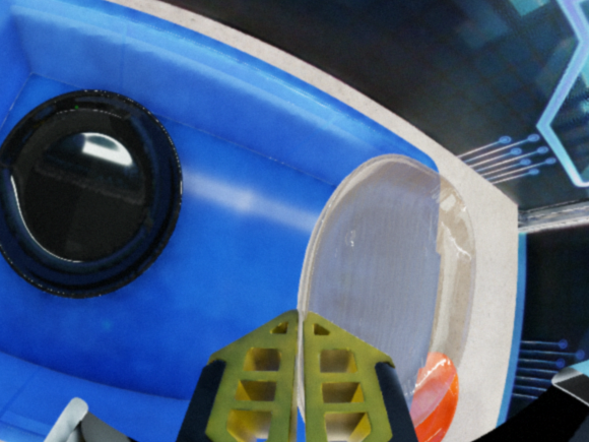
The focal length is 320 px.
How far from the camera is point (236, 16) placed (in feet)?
0.90

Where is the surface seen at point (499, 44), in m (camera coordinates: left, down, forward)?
(-0.195, -0.173, 0.230)

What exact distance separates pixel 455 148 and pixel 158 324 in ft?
1.43

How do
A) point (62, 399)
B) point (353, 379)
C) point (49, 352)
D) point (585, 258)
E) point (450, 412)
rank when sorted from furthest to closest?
point (585, 258)
point (450, 412)
point (49, 352)
point (62, 399)
point (353, 379)

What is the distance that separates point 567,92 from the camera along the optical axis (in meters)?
0.24

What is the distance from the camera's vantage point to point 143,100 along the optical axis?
21.7cm

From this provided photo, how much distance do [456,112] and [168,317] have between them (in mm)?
383

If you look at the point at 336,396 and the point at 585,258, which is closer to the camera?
the point at 336,396

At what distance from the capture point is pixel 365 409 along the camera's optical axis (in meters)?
0.07

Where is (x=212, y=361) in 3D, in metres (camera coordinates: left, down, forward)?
(0.024, 0.040, 0.083)

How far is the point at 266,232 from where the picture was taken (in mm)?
264

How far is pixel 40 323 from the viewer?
6.64 inches

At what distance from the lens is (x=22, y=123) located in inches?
6.48

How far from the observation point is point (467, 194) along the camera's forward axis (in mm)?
435

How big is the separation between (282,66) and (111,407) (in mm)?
334

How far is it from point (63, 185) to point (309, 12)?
257mm
